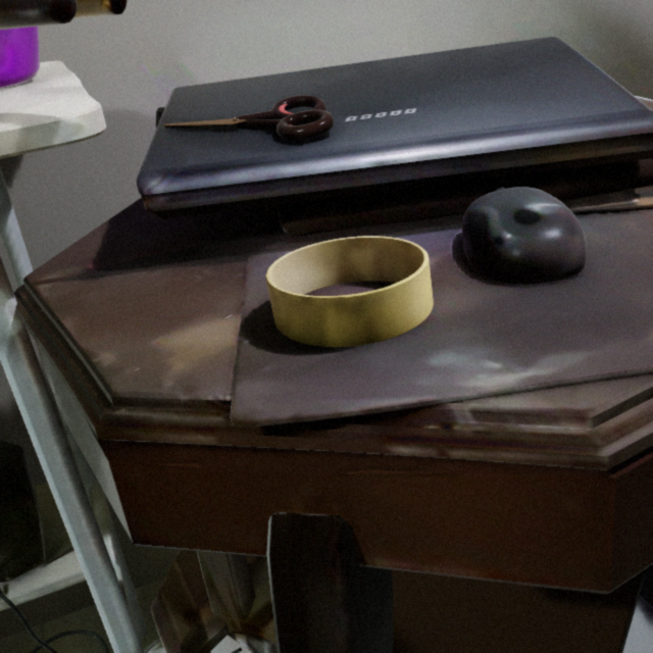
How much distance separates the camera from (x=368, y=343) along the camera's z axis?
1.229 ft

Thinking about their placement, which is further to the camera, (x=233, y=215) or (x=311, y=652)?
(x=233, y=215)

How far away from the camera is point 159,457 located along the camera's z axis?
14.45 inches

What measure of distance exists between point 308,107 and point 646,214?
254mm

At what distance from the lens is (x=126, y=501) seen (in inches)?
15.03

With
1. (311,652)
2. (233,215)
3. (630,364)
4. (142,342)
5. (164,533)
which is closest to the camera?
(630,364)

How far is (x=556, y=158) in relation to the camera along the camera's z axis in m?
0.501

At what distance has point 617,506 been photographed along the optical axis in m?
0.308

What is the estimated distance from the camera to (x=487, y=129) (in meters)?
0.508

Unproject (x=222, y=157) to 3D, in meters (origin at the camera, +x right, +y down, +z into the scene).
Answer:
(-0.068, -0.111, 0.518)

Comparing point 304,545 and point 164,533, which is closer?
point 304,545

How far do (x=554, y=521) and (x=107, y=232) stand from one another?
0.421m

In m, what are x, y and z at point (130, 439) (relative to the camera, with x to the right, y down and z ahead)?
(-0.092, 0.053, 0.367)

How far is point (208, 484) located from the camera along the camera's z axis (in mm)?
357

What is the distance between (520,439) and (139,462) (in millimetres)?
174

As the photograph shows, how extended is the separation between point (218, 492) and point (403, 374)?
100 mm

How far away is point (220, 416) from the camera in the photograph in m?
0.356
